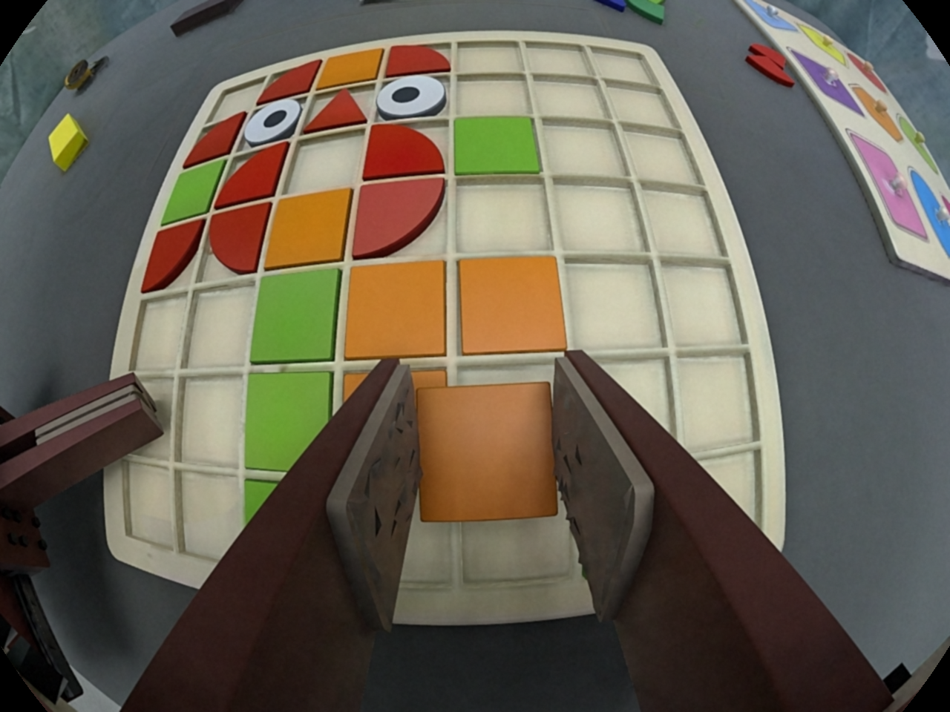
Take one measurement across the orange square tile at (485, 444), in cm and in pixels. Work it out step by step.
Real span ~ 2.6 cm
Edges: (482, 385), (489, 520)
Apparent span = sqrt((489 - 482)**2 + (520 - 385)**2) = 135 px
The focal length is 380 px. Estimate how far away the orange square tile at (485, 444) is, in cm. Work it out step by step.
Depth = focal length * real span / apparent span = 380 * 2.6 / 135 = 7.3 cm
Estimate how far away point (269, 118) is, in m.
0.117
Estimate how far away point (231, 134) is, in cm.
11.6
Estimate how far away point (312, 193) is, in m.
0.106
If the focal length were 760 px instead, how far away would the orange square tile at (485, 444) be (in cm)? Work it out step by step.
Depth = focal length * real span / apparent span = 760 * 2.6 / 135 = 14.6 cm
